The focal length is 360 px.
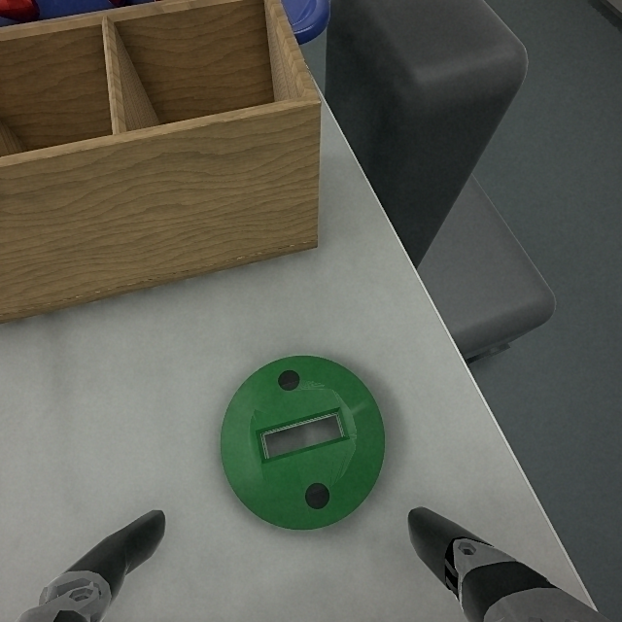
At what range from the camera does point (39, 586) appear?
13.5 centimetres

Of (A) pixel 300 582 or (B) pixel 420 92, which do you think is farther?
(B) pixel 420 92

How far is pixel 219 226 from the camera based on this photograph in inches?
5.93

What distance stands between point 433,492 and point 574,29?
194.2 centimetres

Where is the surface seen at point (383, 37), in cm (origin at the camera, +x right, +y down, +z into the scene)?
(6.1, -23.2, 30.4)

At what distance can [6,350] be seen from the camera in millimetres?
168

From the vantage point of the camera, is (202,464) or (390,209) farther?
(390,209)

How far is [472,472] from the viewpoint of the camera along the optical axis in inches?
5.85

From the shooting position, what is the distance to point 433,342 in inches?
6.66

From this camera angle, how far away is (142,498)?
14.5 centimetres

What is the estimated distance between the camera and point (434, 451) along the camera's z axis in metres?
0.152

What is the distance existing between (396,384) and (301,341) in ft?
0.155

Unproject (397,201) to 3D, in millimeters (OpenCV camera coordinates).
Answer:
(98, -124, 407)

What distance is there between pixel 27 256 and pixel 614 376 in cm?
115.6

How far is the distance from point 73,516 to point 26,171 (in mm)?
129

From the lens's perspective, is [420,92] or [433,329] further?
[420,92]

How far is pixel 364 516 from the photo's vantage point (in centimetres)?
14.3
